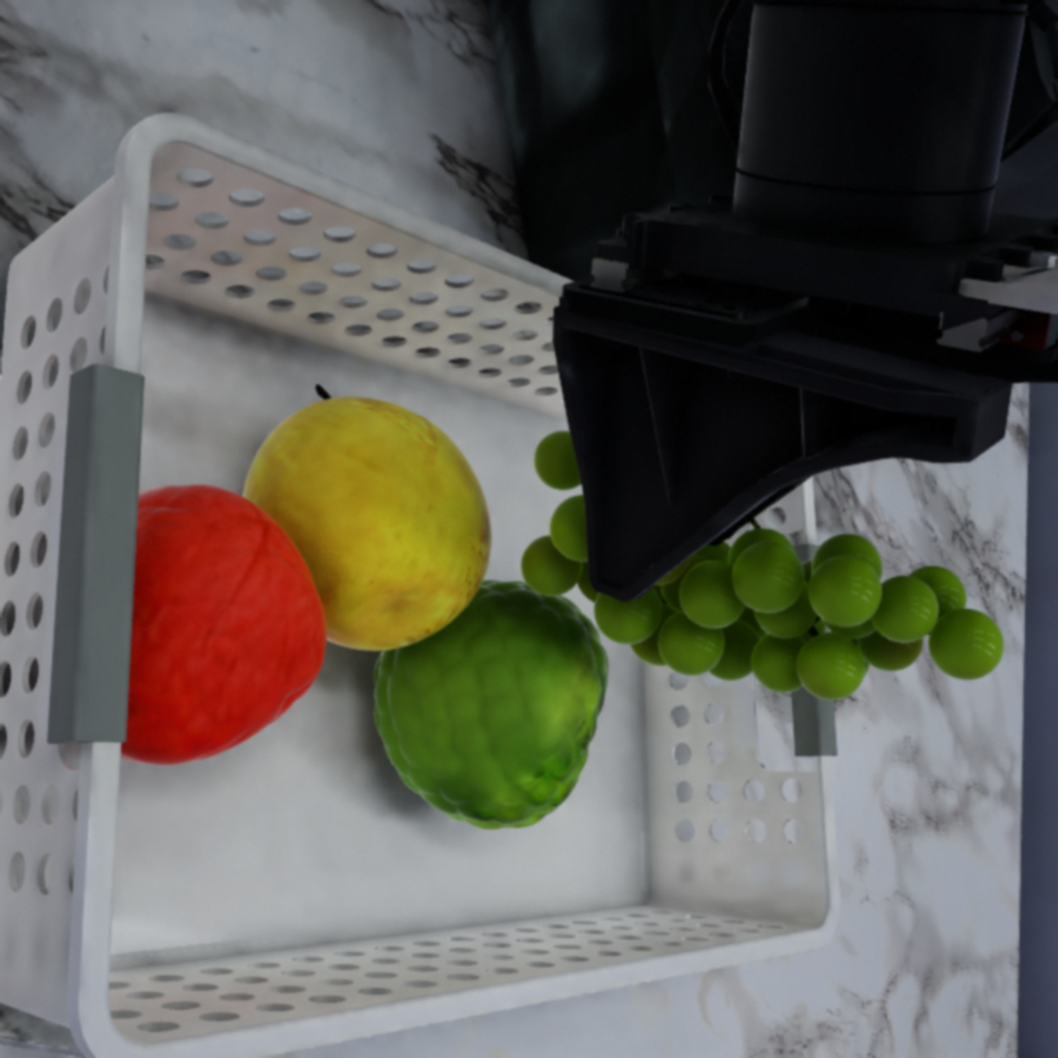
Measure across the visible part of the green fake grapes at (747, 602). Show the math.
True size ≈ 12.8 cm
Edges: (520, 566), (1004, 643)
Apparent size = √((1004 − 520)² + (643 − 566)²) = 490 px
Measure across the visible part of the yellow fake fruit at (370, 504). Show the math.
True size ≈ 7.3 cm
Edges: (311, 403), (442, 628)
Apparent size = √((442 − 311)² + (628 − 403)²) = 260 px
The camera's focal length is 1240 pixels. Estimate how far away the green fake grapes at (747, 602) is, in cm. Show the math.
Depth = focal length × true size ÷ apparent size = 1240 × 12.8 ÷ 490 = 32.4 cm
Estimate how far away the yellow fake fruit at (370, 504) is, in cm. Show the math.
Depth = focal length × true size ÷ apparent size = 1240 × 7.3 ÷ 260 = 34.8 cm
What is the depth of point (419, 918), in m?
0.404
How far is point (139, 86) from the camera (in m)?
0.380
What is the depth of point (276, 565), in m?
0.297
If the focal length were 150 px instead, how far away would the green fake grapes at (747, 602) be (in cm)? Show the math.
Depth = focal length × true size ÷ apparent size = 150 × 12.8 ÷ 490 = 3.9 cm
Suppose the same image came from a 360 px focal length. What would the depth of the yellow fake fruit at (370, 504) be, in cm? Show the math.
Depth = focal length × true size ÷ apparent size = 360 × 7.3 ÷ 260 = 10.1 cm
